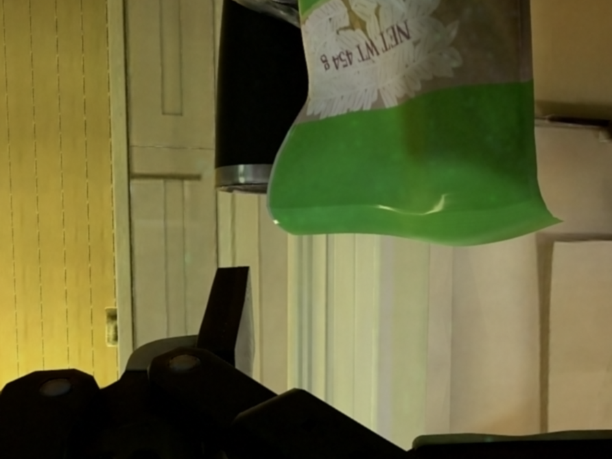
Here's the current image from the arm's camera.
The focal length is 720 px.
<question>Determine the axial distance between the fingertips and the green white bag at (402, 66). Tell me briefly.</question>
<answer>4.4 cm along the approach axis.</answer>
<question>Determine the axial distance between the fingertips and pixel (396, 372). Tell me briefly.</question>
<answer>35.1 cm along the approach axis.</answer>
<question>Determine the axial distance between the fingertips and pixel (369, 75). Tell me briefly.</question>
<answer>6.5 cm along the approach axis.</answer>
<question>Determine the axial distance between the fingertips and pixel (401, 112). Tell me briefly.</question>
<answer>4.7 cm along the approach axis.</answer>
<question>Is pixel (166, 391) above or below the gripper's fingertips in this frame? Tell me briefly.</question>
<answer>Pixel (166, 391) appears below the gripper's fingertips in the frame.</answer>
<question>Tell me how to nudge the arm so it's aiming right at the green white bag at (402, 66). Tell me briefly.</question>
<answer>You'd go 0.4 cm to the left and 4.2 cm up.</answer>
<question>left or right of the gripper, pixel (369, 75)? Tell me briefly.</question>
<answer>Hmm, left.</answer>
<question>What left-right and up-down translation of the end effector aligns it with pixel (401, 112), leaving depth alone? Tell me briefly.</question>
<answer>Just 0.3 cm to the left and 2.9 cm up.</answer>
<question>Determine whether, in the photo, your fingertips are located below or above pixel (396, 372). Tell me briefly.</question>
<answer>The fingertips appear above pixel (396, 372) in the photo.</answer>
